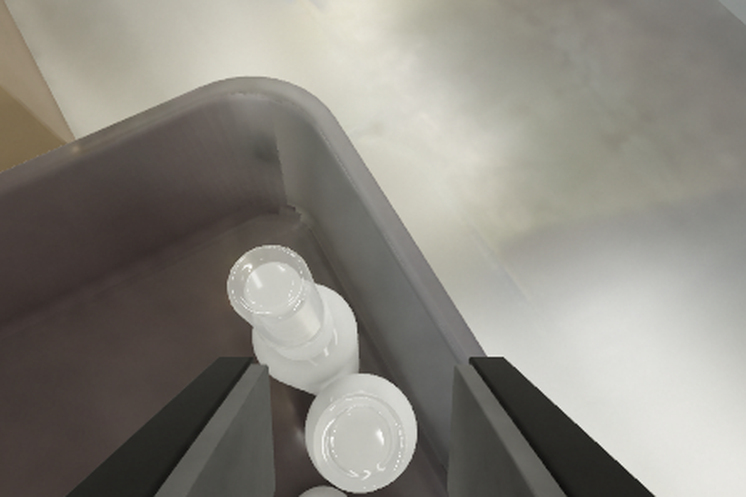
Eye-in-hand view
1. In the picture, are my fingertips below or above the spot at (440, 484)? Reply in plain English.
The fingertips appear above the spot at (440, 484) in the picture.
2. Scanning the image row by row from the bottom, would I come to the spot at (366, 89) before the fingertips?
No.
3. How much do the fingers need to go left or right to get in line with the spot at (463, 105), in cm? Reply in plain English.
To be in line with the spot at (463, 105), the fingertips should slide 7.8 cm right.
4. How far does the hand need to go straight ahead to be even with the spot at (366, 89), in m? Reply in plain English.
To be level with the spot at (366, 89), the gripper must still advance 0.264 m.
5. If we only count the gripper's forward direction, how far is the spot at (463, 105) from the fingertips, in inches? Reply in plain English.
The fingertips would come level with the spot at (463, 105) after a forward move of 10.1 in.
